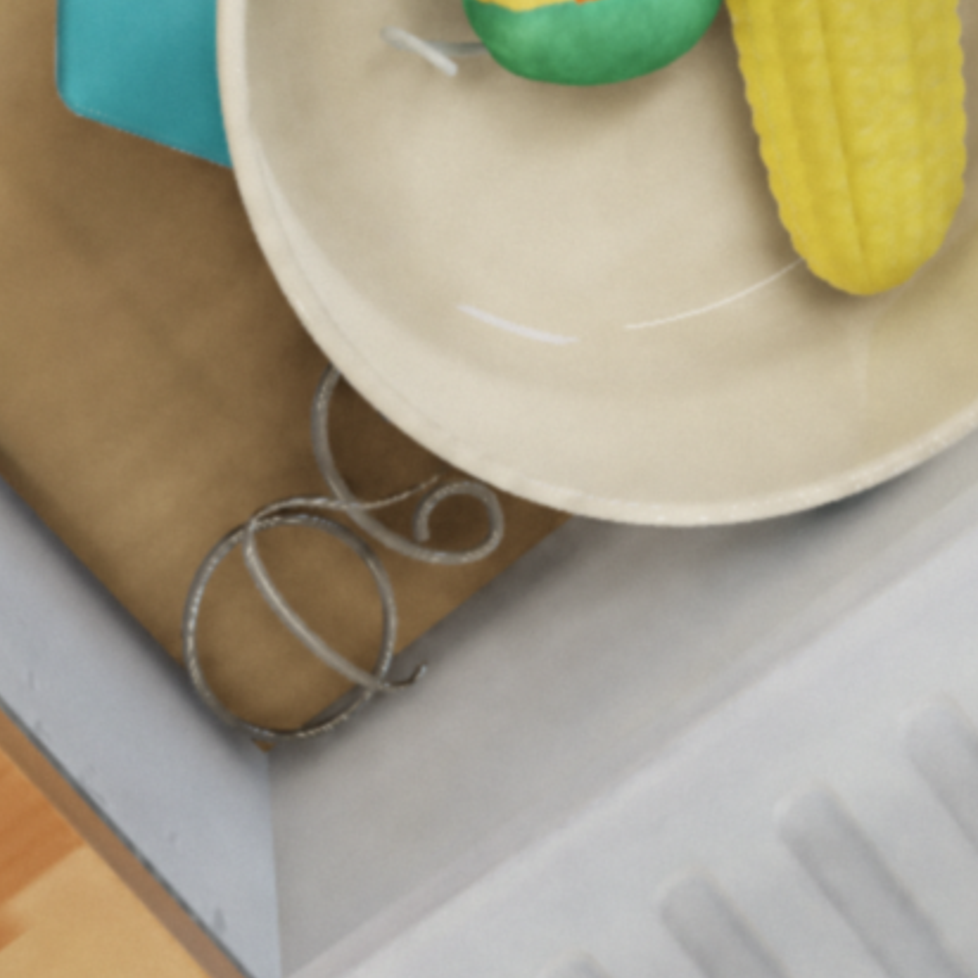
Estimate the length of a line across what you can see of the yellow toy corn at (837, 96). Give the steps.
Physical size ≈ 2.9 cm
Edges: (750, 103), (963, 86)
Size in pixels = sqrt((963 - 750)^2 + (103 - 86)^2) = 214 px
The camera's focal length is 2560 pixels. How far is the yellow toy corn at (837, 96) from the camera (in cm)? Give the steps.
Depth = focal length * physical size / size in pixels = 2560 * 2.9 / 214 = 34.7 cm
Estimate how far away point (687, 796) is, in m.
0.315
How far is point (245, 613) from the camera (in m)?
0.395
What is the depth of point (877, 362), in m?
0.359
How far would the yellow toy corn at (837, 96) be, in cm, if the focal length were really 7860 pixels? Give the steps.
Depth = focal length * physical size / size in pixels = 7860 * 2.9 / 214 = 106.5 cm
